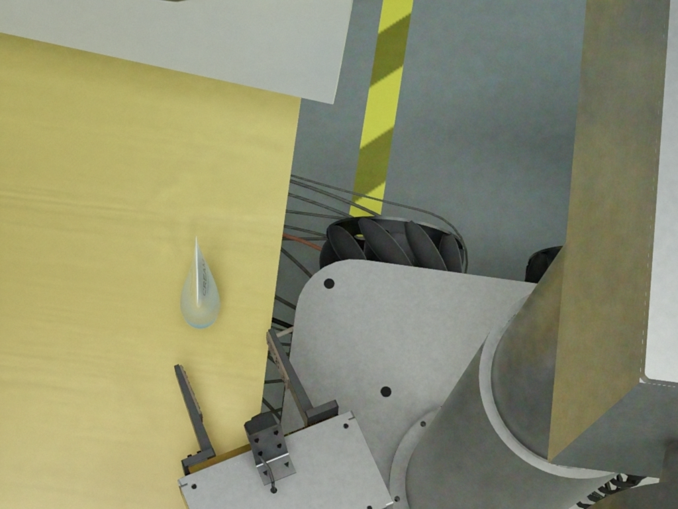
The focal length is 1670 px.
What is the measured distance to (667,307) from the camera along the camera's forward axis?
70.2 centimetres

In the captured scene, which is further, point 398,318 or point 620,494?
point 398,318

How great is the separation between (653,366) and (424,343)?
1.205 metres

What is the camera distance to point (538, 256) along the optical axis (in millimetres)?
2099

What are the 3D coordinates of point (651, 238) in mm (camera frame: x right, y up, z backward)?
(134, 7, -715)

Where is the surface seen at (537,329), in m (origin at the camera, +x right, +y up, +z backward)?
(0.135, -0.050, -1.131)

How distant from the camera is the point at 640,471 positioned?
2.906 feet

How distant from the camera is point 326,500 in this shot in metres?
1.296

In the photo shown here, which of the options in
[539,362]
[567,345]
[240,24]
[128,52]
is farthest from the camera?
[128,52]

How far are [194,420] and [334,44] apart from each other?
0.323 m

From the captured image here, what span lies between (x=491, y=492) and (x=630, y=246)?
2.409 feet

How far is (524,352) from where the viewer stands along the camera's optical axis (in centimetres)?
118.4

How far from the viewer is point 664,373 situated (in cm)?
69.4

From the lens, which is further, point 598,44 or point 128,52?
point 128,52

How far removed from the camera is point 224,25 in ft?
4.046

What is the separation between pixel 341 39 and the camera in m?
1.215

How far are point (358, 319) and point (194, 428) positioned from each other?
589 mm

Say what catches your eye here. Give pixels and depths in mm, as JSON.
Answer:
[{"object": "blue white cream tube", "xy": [199, 289], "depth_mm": 1301}]
